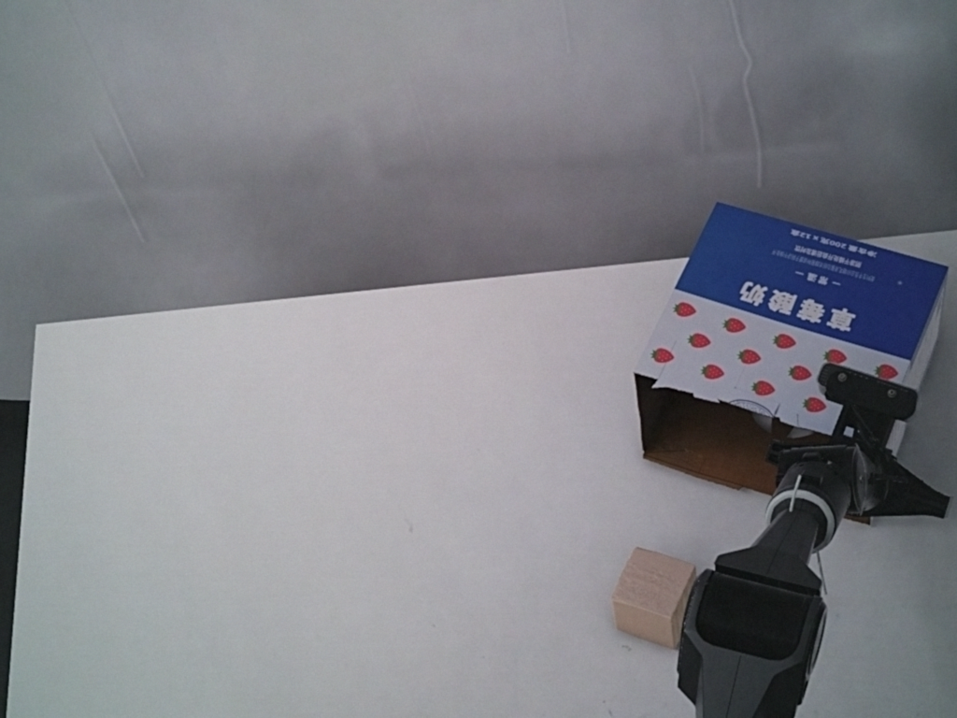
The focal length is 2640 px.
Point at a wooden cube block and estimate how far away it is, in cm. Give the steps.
Location: (658, 577)
Endpoints: (638, 638), (666, 555)
Apparent size = √((666 - 638)² + (638 - 555)²) = 88 px
True size ≈ 8.2 cm
Depth = focal length · true size / apparent size = 2640 · 8.2 / 88 = 246.0 cm
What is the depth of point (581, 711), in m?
2.341
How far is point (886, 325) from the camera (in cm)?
238.7
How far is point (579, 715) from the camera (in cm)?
233.9
